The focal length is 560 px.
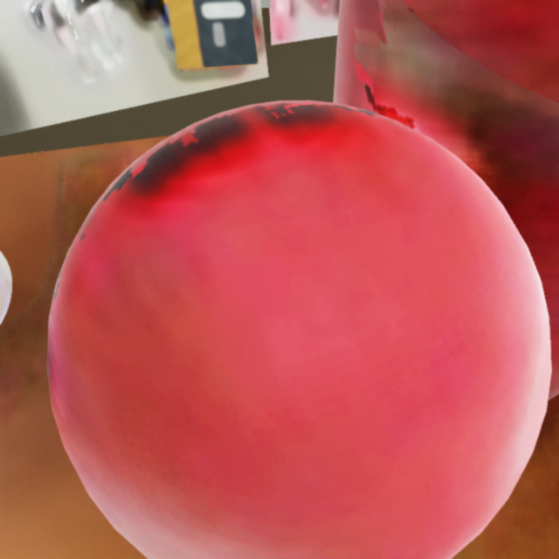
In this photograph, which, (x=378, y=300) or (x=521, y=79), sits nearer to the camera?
(x=378, y=300)

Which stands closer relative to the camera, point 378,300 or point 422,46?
point 378,300

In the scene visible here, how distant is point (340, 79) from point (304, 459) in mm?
106

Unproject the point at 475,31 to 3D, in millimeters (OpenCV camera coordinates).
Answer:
(29, -36, 82)

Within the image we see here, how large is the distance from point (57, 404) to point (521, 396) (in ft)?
0.18

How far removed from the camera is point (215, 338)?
0.06 meters

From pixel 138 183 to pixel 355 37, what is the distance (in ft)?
0.23

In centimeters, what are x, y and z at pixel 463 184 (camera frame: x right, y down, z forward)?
(2.2, -1.1, 6.7)

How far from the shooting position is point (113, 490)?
63 millimetres

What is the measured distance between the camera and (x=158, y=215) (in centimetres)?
6.2

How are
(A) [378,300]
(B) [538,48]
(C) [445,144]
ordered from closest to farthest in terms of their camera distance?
(A) [378,300]
(B) [538,48]
(C) [445,144]

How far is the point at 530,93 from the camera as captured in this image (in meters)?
0.08

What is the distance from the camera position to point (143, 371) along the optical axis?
57 millimetres

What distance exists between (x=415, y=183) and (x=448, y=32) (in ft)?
0.12

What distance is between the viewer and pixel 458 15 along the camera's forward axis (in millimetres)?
83

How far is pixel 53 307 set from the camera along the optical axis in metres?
0.07

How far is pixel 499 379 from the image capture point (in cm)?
5.9

